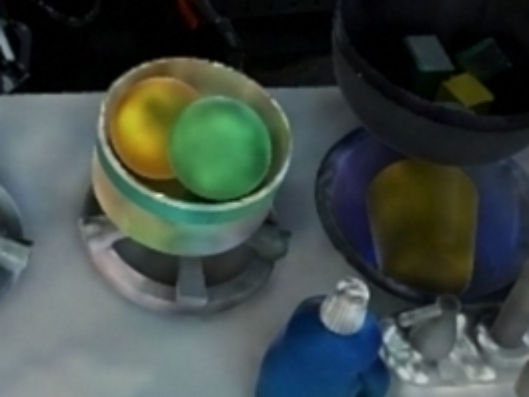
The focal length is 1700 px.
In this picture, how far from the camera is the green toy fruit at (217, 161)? about 102.0 cm
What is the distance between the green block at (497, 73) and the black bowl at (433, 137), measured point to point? about 10.5 cm
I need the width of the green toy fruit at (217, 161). about 6.2 cm
